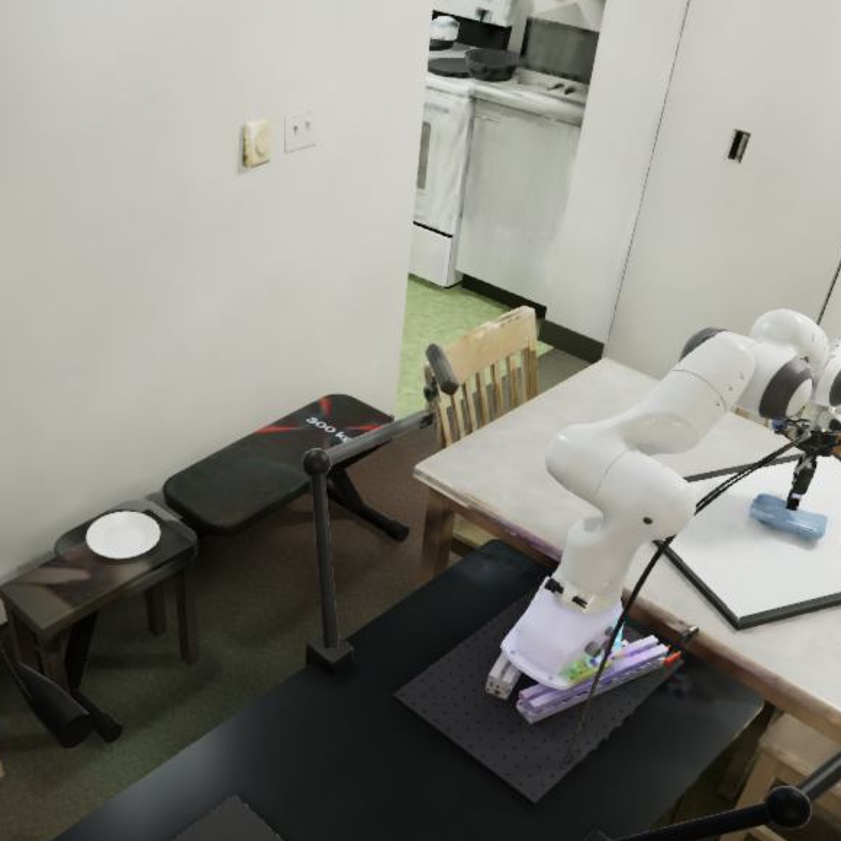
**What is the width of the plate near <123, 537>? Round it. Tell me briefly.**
0.2 m or so.

